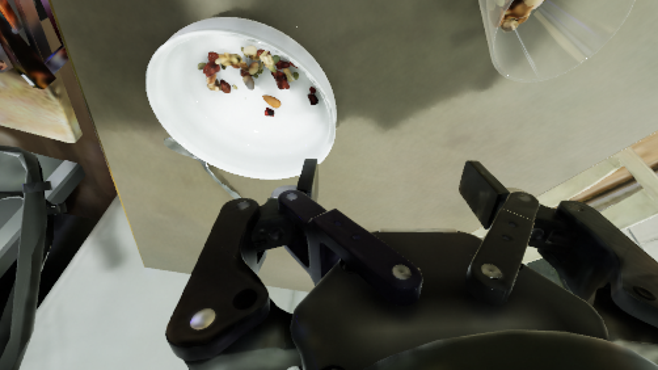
### Which way is the white bowl at (x=174, y=74) from the gripper, left or right? Answer in JSON.
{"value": "left"}

### Aligning with the clear cup at (x=585, y=9). Lateral correction? Vertical correction, in cm? Answer in JSON. Positive means left and down.
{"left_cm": -13.7, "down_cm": -8.5}

### what in-plane offset gets the end effector aligned with point (x=70, y=32) in the wrist cam view
(in cm) Answer in JSON. Use signs: + is left and down.
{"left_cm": 28.4, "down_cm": -7.0}

### lateral offset of point (x=101, y=41) from the gripper fingers, in cm? Answer in JSON. Count left as positive.
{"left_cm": 26.0}

### Depth of the white bowl at (x=174, y=74) from the viewer, in cm? Answer in JSON.
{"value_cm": 24.4}

